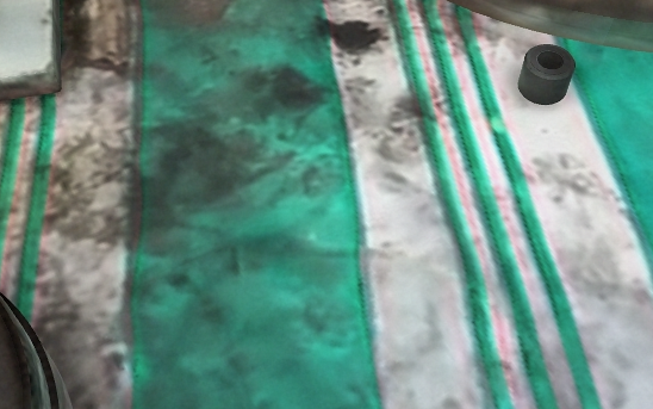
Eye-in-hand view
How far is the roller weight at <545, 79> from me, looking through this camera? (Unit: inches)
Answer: 11.8 in
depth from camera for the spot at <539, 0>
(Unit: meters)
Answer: 0.323 m
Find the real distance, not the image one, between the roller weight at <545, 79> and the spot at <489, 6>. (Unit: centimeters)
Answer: 5.3 cm
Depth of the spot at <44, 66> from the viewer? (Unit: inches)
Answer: 12.0 in
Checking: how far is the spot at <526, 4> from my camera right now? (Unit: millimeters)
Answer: 327 mm
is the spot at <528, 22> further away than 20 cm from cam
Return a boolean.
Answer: True
